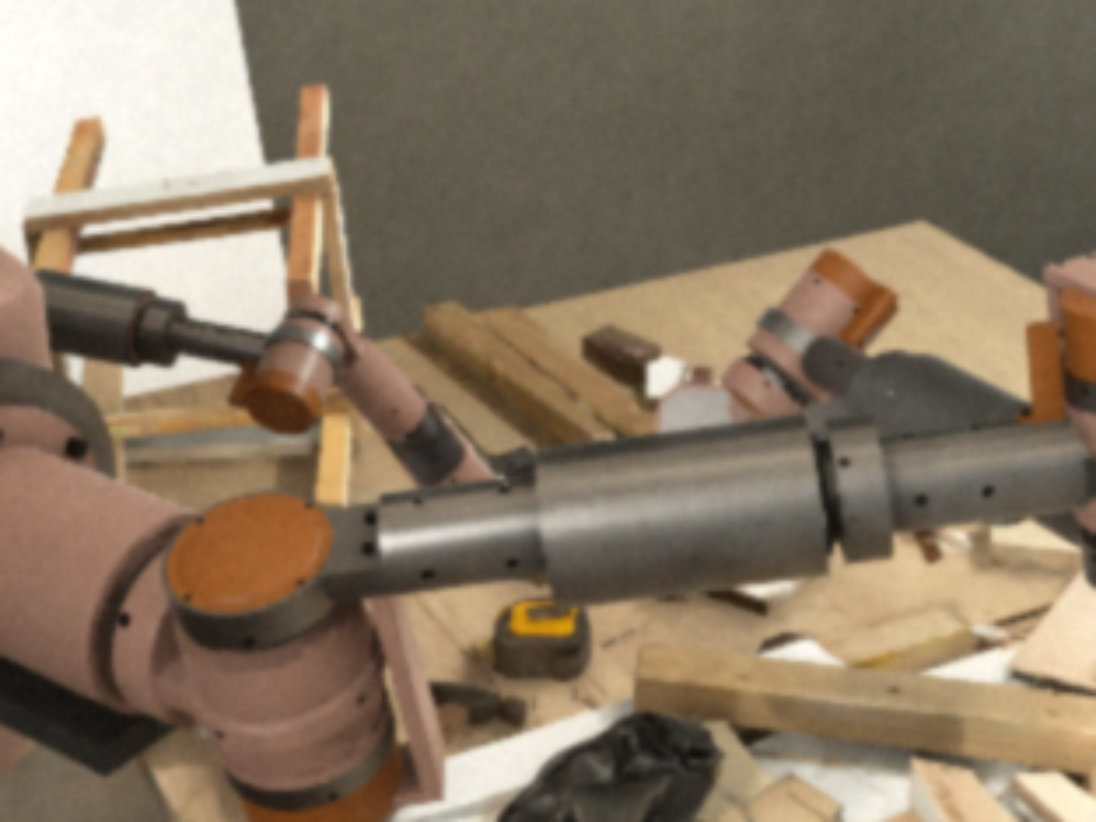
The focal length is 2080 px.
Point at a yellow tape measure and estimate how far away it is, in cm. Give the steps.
Position in the image: (562, 659)
Edge pixels: (490, 640), (591, 640)
Span in pixels = 591 − 490 = 101 px
Real span ≈ 8.3 cm
Distance = focal length × real span ÷ span in pixels = 2080 × 8.3 ÷ 101 = 170.9 cm
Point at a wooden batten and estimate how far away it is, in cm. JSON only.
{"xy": [470, 334], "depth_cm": 225.8}
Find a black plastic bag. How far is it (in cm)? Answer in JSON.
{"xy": [579, 806], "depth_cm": 140.4}
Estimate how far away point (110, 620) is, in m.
0.905
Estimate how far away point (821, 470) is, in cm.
82.4
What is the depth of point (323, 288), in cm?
340.7
